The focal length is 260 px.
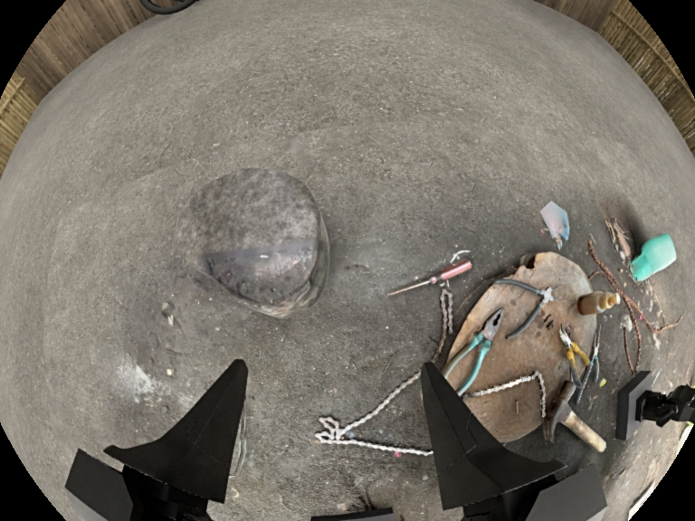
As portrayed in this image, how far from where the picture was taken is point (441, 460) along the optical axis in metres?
0.086

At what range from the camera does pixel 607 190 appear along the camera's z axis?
530 mm

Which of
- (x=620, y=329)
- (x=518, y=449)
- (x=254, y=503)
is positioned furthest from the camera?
(x=620, y=329)

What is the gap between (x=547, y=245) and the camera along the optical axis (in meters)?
0.454

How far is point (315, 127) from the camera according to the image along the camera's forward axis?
56.4cm

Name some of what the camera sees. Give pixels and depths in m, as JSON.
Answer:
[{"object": "teal handled pliers", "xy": [482, 343], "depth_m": 0.348}, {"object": "yellow handled pliers", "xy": [575, 375], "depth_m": 0.305}, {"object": "silver bicycle chain", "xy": [392, 448], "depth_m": 0.353}, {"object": "dark grey handled pliers", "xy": [547, 291], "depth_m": 0.369}, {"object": "red handled screwdriver", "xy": [452, 269], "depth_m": 0.425}, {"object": "dark stump", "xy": [232, 219], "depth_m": 0.333}]

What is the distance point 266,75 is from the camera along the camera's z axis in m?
0.645

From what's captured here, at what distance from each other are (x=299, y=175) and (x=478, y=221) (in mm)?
373

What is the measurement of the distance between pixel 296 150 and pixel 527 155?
22.84 inches

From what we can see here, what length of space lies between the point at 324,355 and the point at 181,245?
277mm

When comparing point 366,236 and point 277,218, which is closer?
point 277,218

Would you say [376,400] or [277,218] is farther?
[376,400]

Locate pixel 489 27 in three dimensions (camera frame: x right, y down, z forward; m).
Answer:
(0.720, -1.184, 0.829)

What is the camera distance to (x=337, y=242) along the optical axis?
1.554ft

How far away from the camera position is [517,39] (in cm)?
81.5

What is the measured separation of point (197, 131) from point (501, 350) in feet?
2.782

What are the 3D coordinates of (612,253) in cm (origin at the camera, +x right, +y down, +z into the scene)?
(74.0, -1.9, 47.3)

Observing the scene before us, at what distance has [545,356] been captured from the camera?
348 millimetres
